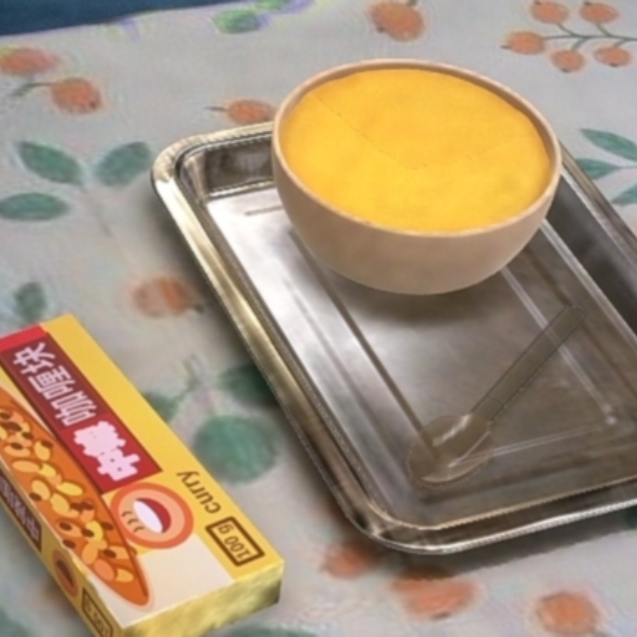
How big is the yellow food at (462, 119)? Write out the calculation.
Actual size: about 7.6 cm
Edge pixels: (343, 119), (527, 119)
Size in the image = 527 - 343 = 184 px
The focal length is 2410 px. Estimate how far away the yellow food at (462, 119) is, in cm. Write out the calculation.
Distance from the camera = focal length * actual size / size in the image = 2410 * 7.6 / 184 = 99.5 cm
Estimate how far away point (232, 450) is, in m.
0.91
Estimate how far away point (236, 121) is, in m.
1.06
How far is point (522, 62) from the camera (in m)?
1.12
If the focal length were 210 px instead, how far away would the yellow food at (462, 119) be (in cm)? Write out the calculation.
Distance from the camera = focal length * actual size / size in the image = 210 * 7.6 / 184 = 8.7 cm
